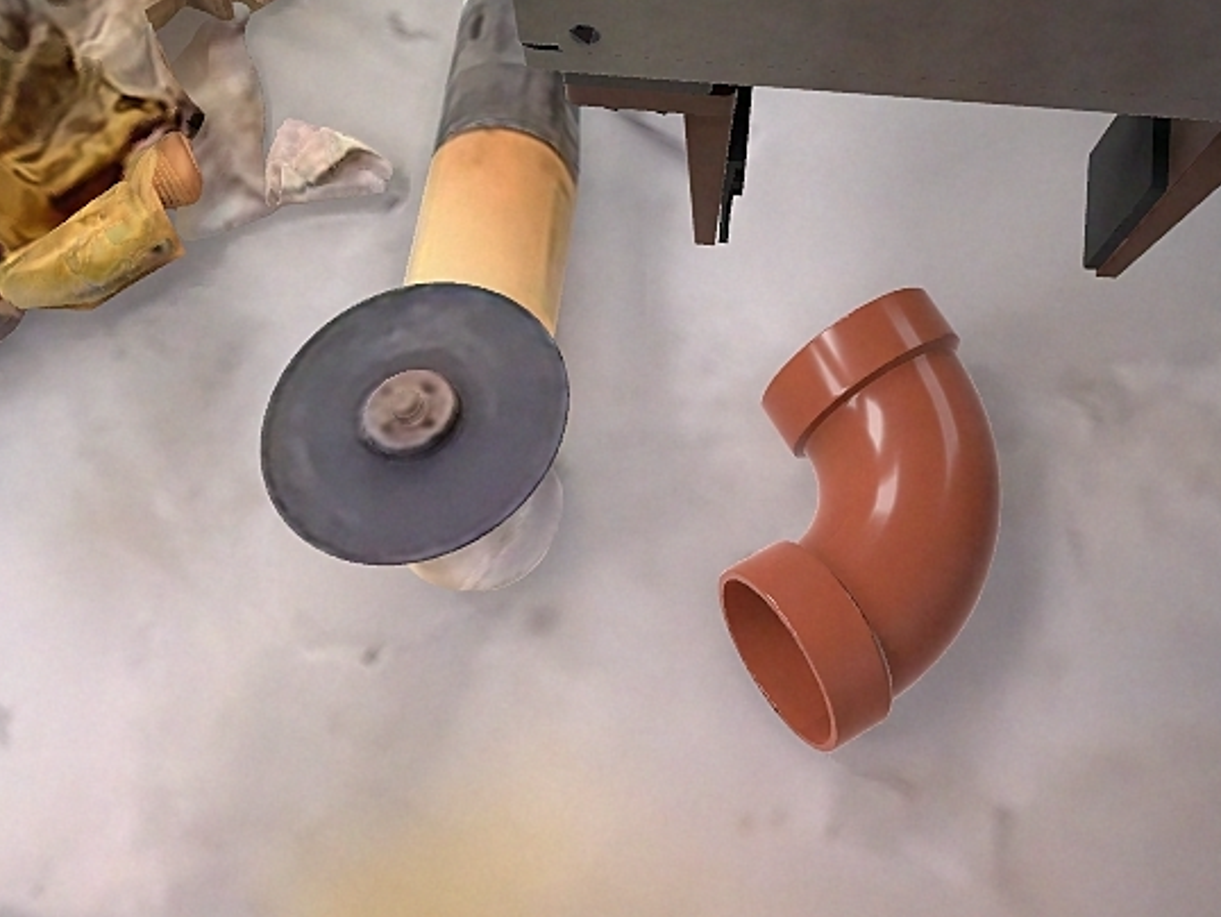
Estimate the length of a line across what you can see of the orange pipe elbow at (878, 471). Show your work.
Physical size: about 15.8 cm
Edges: (814, 748), (922, 288)
Size in pixels = sqrt((922 - 814)^2 + (748 - 288)^2) = 473 px
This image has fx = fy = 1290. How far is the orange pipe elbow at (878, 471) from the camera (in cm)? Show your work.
Distance = focal length * physical size / size in pixels = 1290 * 15.8 / 473 = 43.1 cm
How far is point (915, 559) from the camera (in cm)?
40.5
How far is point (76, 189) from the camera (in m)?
0.576
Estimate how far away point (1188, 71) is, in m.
0.178
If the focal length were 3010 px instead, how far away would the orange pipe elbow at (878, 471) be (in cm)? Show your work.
Distance = focal length * physical size / size in pixels = 3010 * 15.8 / 473 = 100.5 cm
